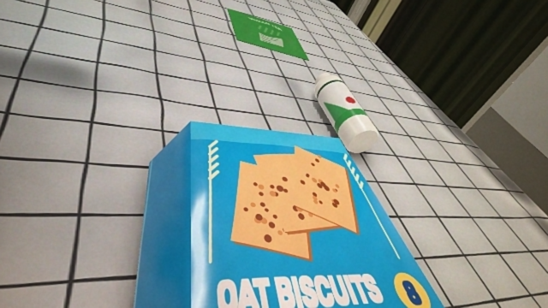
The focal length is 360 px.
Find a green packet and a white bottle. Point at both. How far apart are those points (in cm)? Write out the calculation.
Green packet: pixel (278, 42), depth: about 45.4 cm
White bottle: pixel (330, 102), depth: about 35.2 cm
Offset across the image: about 10.4 cm
Depth offset = 45.4 - 35.2 = 10.2 cm
Distance = sqrt(offset across the image^2 + depth offset^2) = sqrt(10.4^2 + 10.2^2) = 14.6 cm
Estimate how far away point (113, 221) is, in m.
0.197
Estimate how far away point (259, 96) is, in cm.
35.2
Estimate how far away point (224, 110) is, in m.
0.312
